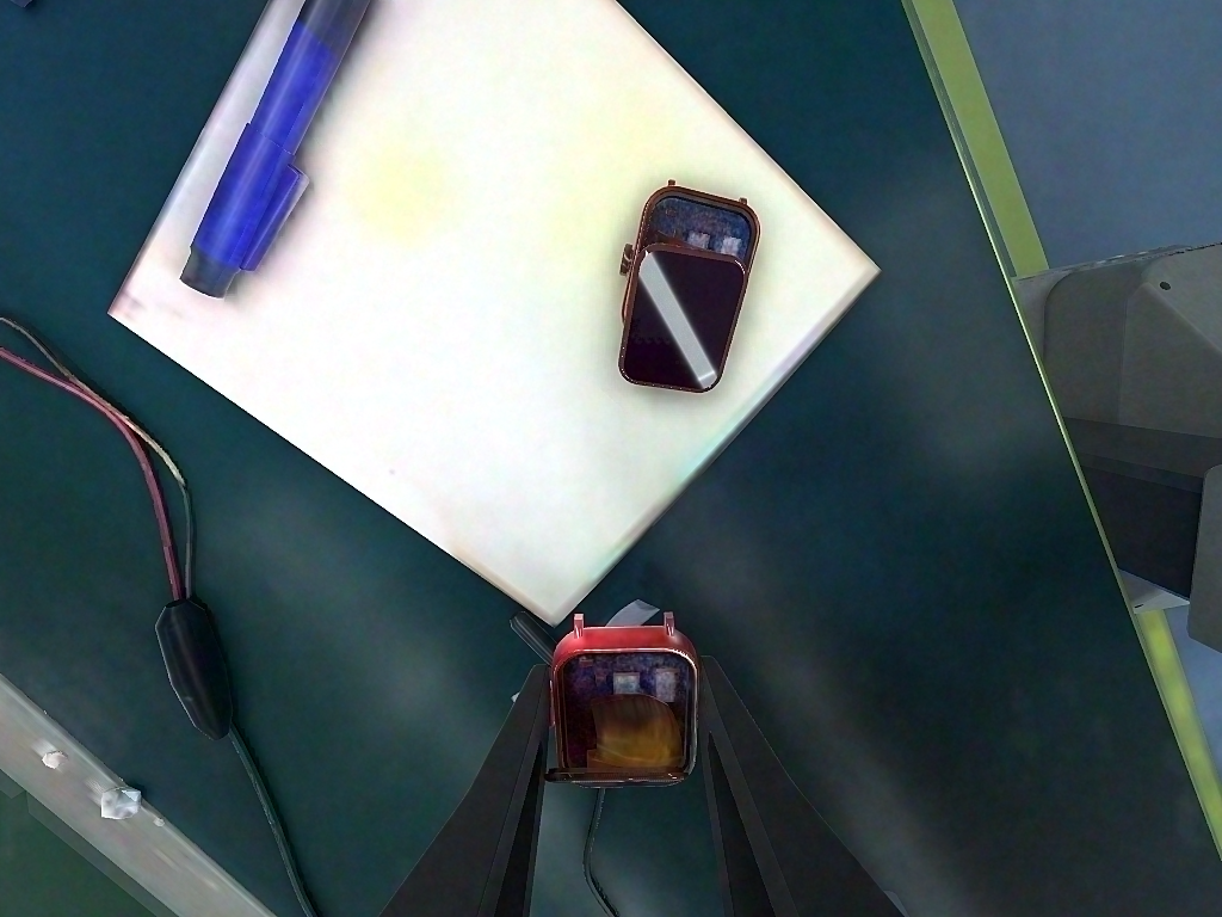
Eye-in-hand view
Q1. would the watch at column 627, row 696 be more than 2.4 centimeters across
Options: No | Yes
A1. Yes

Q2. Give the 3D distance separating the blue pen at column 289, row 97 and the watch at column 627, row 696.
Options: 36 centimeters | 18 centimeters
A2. 18 centimeters

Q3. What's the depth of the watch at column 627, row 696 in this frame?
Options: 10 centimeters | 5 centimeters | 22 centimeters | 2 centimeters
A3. 10 centimeters

